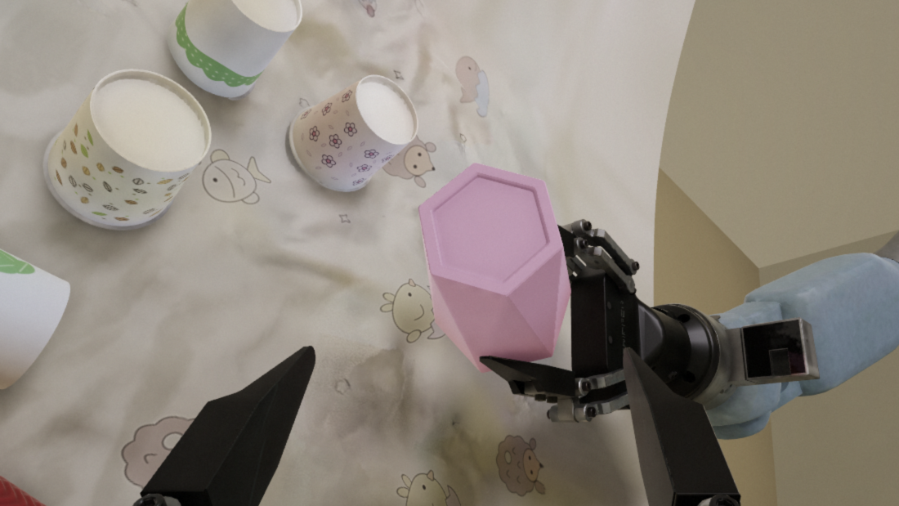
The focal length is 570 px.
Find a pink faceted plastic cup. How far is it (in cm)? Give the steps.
Position in the image: (492, 218)
Endpoints: (428, 276), (564, 252)
Size in the image = √((564 - 428)² + (276 - 252)²) = 138 px
Actual size ≈ 4.8 cm
Distance from the camera = focal length × actual size / size in the image = 570 × 4.8 / 138 = 19.8 cm
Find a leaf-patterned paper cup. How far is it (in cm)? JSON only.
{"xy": [136, 141], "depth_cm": 27.8}
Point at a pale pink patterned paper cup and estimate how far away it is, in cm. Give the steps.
Position in the image: (368, 110)
Endpoints: (299, 165), (414, 106)
Size in the image = √((414 - 299)² + (165 - 106)²) = 129 px
Actual size ≈ 9.5 cm
Distance from the camera = focal length × actual size / size in the image = 570 × 9.5 / 129 = 42.0 cm
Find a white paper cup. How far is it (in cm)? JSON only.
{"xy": [246, 1], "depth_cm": 33.7}
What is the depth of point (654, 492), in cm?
12.5
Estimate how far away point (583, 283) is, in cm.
34.1
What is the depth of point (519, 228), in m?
0.204
